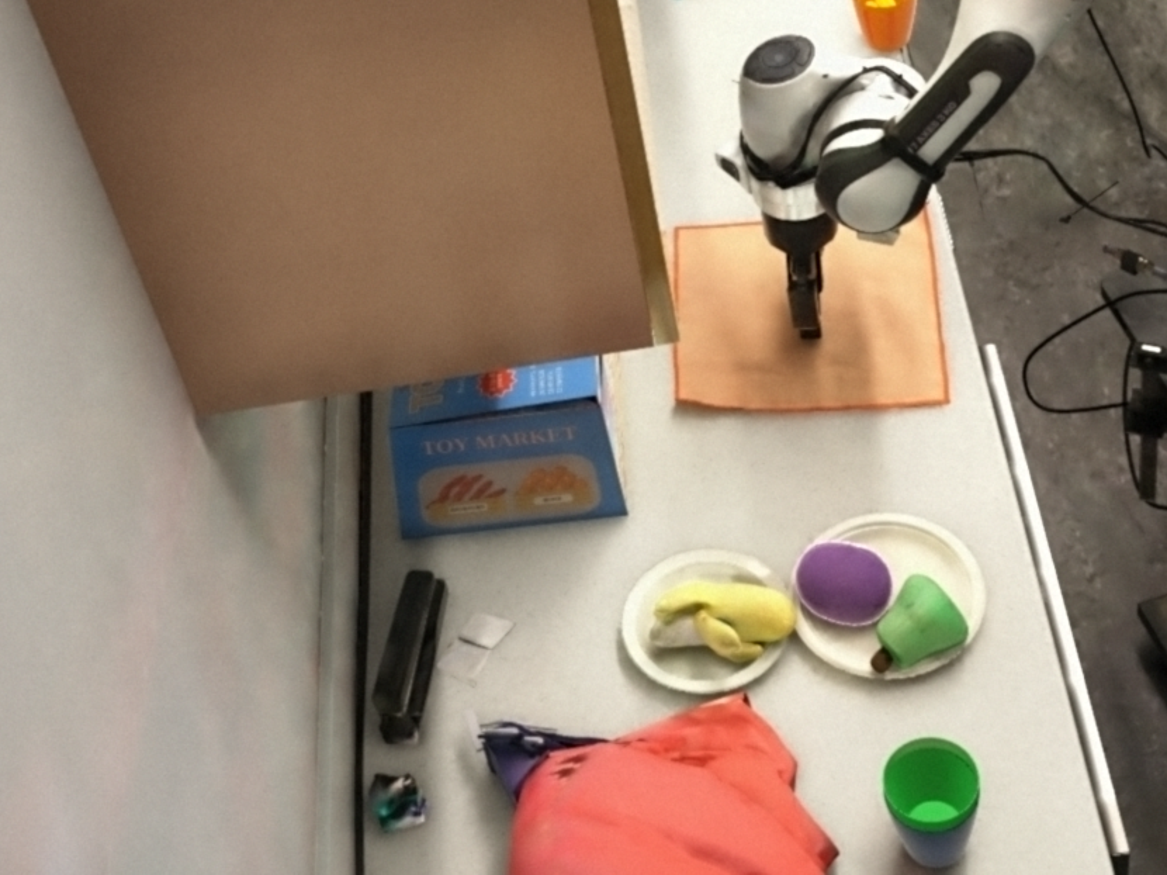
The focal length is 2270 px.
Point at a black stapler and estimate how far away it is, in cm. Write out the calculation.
Position in the image: (423, 618)
Endpoints: (389, 743), (427, 569)
Span in pixels = √((427 − 389)² + (743 − 569)²) = 178 px
True span ≈ 16.8 cm
Distance from the camera = focal length × true span / span in pixels = 2270 × 16.8 / 178 = 214.2 cm
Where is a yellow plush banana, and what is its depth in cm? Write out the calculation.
Position in the image: (731, 618)
Endpoints: (655, 605), (791, 632)
Span in pixels = √((791 − 655)² + (632 − 605)²) = 139 px
True span ≈ 12.5 cm
Distance from the camera = focal length × true span / span in pixels = 2270 × 12.5 / 139 = 204.1 cm
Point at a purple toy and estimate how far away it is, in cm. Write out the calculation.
Position in the image: (855, 588)
Endpoints: (796, 570), (892, 594)
Span in pixels = √((892 − 796)² + (594 − 570)²) = 99 px
True span ≈ 8.9 cm
Distance from the camera = focal length × true span / span in pixels = 2270 × 8.9 / 99 = 204.1 cm
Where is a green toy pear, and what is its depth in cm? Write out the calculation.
Position in the image: (928, 615)
Endpoints: (876, 635), (954, 602)
Span in pixels = √((954 − 876)² + (635 − 602)²) = 85 px
True span ≈ 7.5 cm
Distance from the camera = focal length × true span / span in pixels = 2270 × 7.5 / 85 = 200.3 cm
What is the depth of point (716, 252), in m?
2.441
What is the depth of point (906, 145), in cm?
202.1
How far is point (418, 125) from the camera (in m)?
1.519
